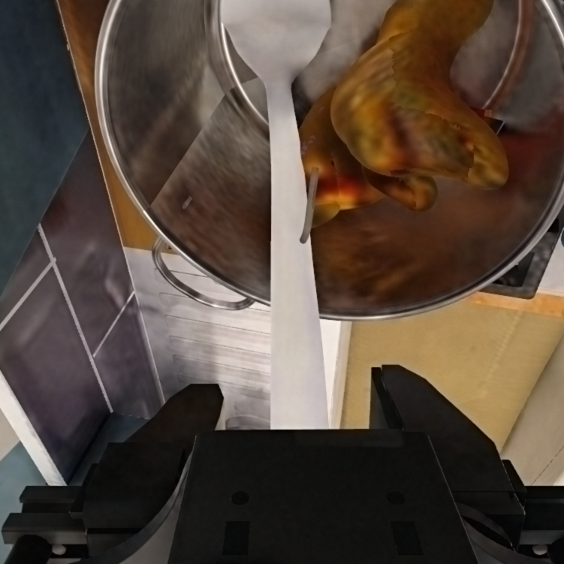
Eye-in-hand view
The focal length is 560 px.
1. Give me the depth of the spot at pixel <229, 190>.
15.7 cm
2. distance from camera to the white spoon @ <278, 45>?
15.4 cm
3. How far away does the spot at pixel <367, 8> sit from the point where this was shot?
14.7 cm
4. camera to the spot at pixel <279, 556> longer than camera to the spot at pixel <51, 95>?
nope
